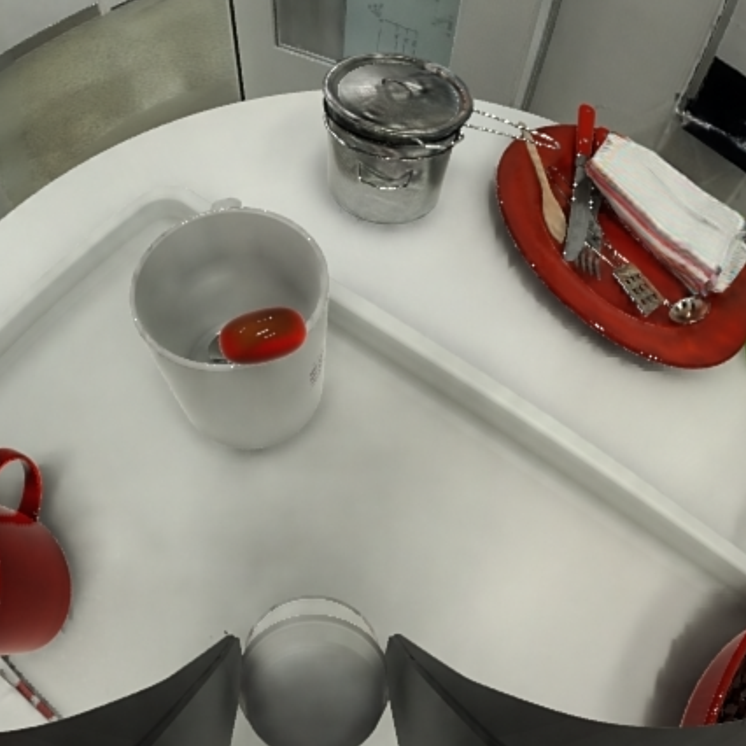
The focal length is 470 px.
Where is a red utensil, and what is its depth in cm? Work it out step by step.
Location: (256, 330)
Edge pixels: (251, 312), (262, 365)
Span in the image = sqrt((262 - 251)^2 + (365 - 312)^2) = 54 px
Actual span: about 1.1 cm
Depth = focal length * actual span / span in the image = 470 * 1.1 / 54 = 9.6 cm
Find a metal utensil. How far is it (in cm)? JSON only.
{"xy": [640, 282], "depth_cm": 29.6}
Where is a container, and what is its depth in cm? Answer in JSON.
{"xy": [305, 699], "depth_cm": 7.0}
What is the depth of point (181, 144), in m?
0.396
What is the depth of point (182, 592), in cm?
20.3
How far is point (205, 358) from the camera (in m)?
0.267
